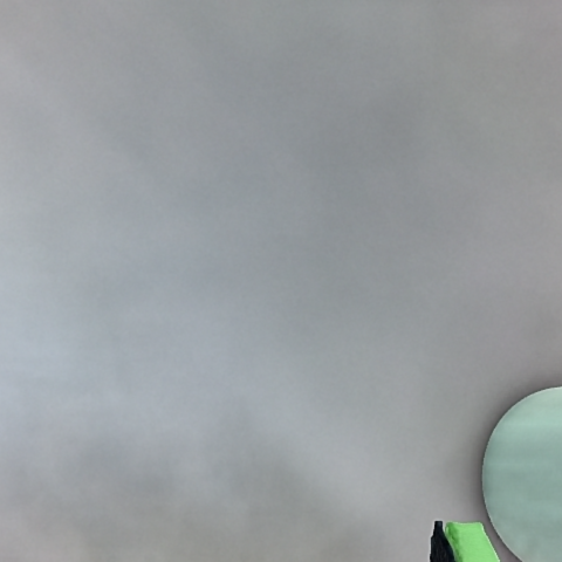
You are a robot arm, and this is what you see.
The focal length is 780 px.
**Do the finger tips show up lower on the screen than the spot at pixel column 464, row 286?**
yes

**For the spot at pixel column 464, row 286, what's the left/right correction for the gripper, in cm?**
right by 9.1 cm

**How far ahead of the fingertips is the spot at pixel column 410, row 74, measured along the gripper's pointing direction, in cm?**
16.8 cm

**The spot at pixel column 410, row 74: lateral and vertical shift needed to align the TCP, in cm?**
right by 7.3 cm, up by 7.4 cm

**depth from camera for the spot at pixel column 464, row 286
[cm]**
28.6 cm

